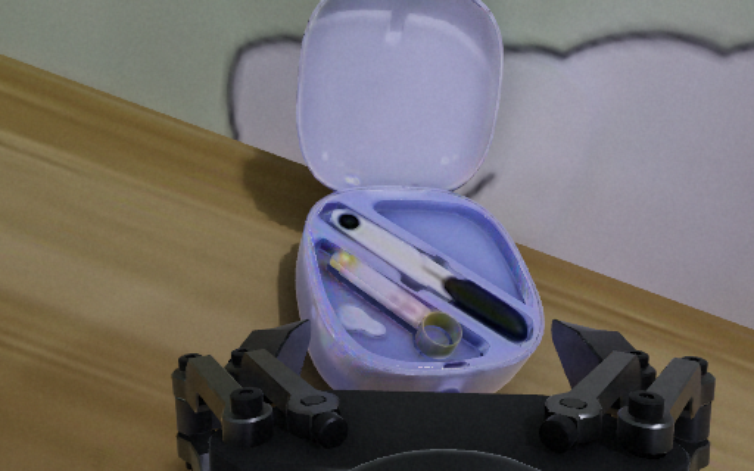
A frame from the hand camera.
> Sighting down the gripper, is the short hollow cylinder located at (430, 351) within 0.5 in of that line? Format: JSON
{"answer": false}
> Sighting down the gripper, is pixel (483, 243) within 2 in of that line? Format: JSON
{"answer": true}
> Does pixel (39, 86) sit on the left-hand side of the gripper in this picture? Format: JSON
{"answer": true}
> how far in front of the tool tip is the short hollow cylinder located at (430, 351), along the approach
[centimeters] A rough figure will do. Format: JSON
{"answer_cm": 5}
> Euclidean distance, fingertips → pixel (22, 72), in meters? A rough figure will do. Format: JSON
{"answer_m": 0.33}
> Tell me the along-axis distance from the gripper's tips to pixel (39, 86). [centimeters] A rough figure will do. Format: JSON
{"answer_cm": 17}
